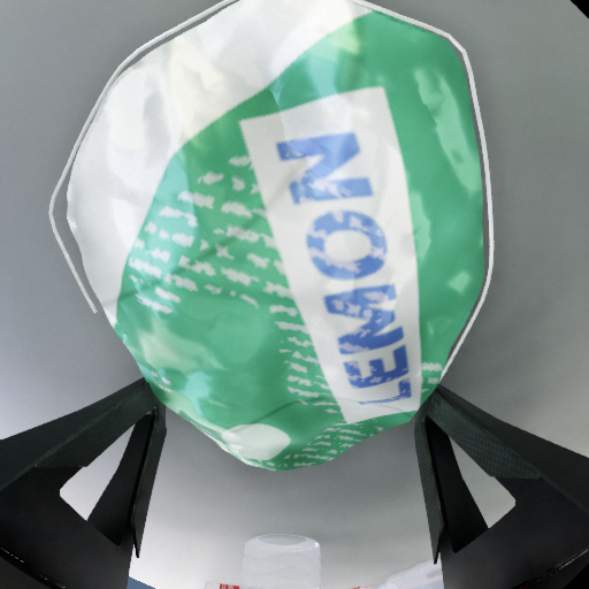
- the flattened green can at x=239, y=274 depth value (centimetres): 6.0
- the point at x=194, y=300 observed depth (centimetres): 6.2
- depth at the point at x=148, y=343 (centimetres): 7.5
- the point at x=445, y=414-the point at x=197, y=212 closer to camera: point at x=197, y=212
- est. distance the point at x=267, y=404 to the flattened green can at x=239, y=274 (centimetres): 4.2
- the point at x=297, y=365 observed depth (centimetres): 7.6
